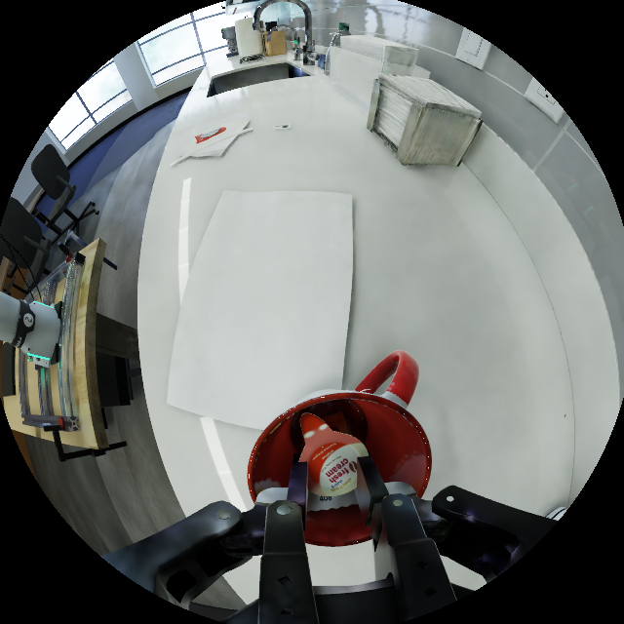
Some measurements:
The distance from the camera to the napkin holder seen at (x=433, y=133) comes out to 22.2 cm.
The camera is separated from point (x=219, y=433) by 18.5 cm.
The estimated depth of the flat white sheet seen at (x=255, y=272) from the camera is 23.2 cm.
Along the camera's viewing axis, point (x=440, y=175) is 28.4 cm out.
